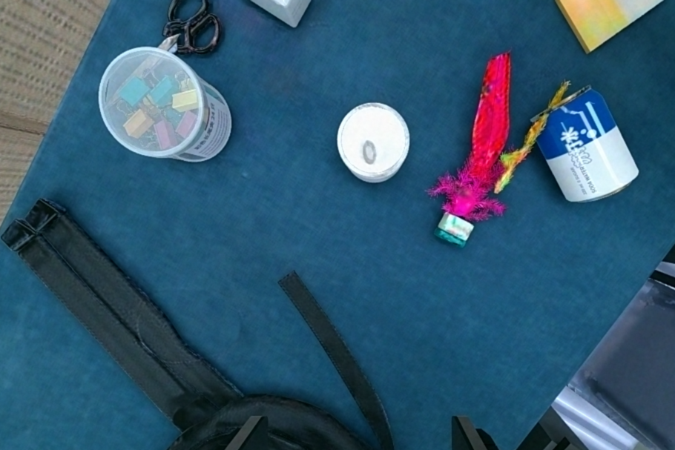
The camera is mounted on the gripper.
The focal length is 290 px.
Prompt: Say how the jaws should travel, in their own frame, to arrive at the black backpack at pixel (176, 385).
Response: left by 0.248 m, down by 0.082 m, forward by 0.232 m

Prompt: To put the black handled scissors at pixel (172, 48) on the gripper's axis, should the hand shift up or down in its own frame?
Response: up

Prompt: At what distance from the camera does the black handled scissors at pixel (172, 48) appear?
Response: approximately 0.325 m

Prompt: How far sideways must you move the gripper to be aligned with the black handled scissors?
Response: left by 0.224 m

